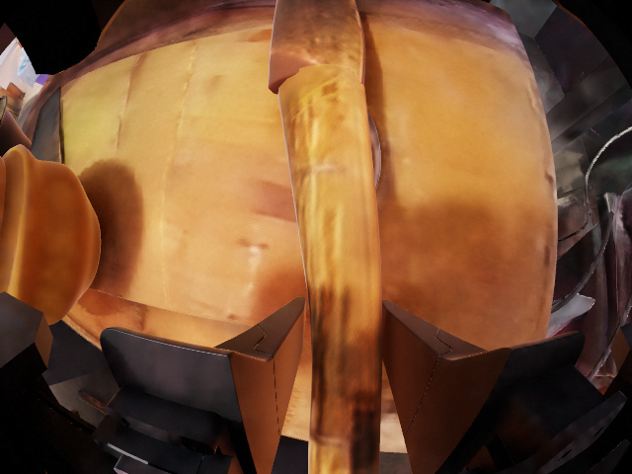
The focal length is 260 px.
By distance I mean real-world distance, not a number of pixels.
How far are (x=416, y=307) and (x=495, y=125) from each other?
16.8 cm

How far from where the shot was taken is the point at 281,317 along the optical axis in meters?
0.080

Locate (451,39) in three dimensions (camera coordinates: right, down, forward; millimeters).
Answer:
(141, -206, 190)

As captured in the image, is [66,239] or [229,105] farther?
[229,105]

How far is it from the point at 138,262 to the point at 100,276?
47mm

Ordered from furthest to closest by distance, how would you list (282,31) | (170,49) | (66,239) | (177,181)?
1. (170,49)
2. (177,181)
3. (282,31)
4. (66,239)

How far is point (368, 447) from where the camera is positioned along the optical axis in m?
0.072

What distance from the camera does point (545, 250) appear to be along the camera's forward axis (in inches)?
6.12

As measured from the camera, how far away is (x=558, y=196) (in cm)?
30.2

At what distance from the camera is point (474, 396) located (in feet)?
0.127

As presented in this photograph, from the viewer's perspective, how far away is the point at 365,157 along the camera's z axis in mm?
106

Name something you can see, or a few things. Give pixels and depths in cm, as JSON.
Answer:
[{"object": "cleaver", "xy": [46, 124], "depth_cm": 17.8}, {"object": "long flat brown strip", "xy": [336, 164], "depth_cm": 10.0}]

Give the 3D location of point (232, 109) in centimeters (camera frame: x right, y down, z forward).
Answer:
(-6.0, -9.3, 16.7)

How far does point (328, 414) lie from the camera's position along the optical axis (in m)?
0.077

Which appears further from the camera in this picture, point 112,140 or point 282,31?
point 112,140

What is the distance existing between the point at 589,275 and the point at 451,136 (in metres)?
0.238

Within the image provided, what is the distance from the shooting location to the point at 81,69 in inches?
9.07
